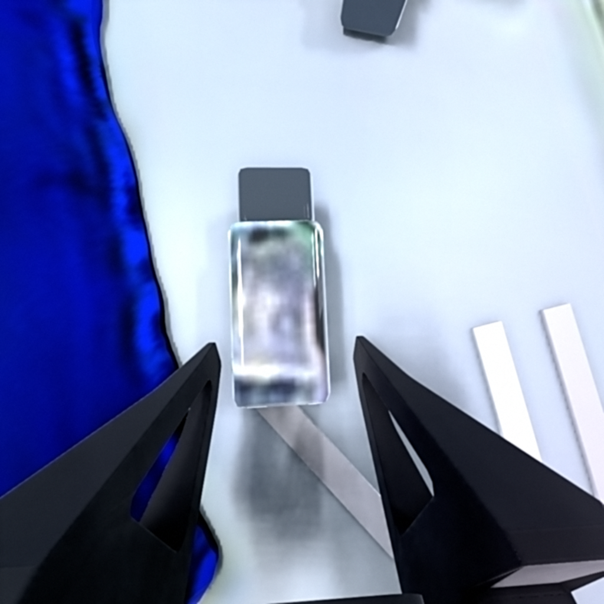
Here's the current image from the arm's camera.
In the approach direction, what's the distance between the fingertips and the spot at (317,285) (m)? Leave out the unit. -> 0.006
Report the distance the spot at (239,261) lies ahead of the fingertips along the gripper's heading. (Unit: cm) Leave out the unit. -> 1.2
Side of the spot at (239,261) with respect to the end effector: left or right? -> left
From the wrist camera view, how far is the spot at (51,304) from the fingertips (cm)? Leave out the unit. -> 9.3
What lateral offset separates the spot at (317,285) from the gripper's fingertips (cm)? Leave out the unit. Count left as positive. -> -1.2
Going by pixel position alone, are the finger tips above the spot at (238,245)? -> no
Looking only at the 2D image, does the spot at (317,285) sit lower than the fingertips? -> no
